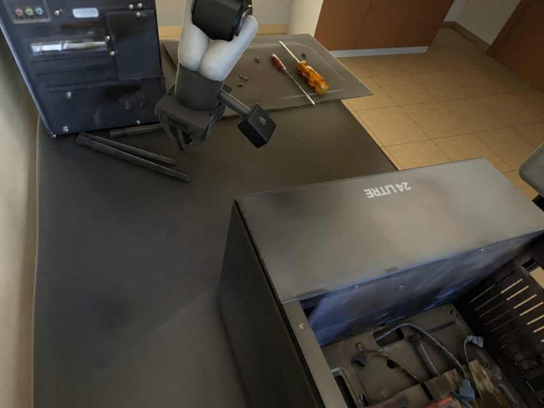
- Which one is more distant from the lens: point <224, 189> or the orange handled screwdriver located at <317, 85>?
Options: point <224, 189> | the orange handled screwdriver located at <317, 85>
- the orange handled screwdriver located at <317, 85>
- What's the distance from my viewpoint to point <424, 298>?
Options: 0.70m | 0.41m
- 0.41m
- For this image, determine the depth of the thin dark rod located at <124, 154>.
Options: 2.27m | 1.13m | 0.56m | 4.55m
- 0.56m
- Quick one: depth of point <505, 316>?
Options: 0.43m | 0.05m | 0.22m | 0.11m
- 0.43m
- Which is further off, point <79, 56> or point <263, 311>?
Options: point <263, 311> | point <79, 56>
- point <79, 56>
- From where the camera is, is the black computer case located at <428, 260> the more distant one compared to point <121, 352>?
Options: Yes | No
- No
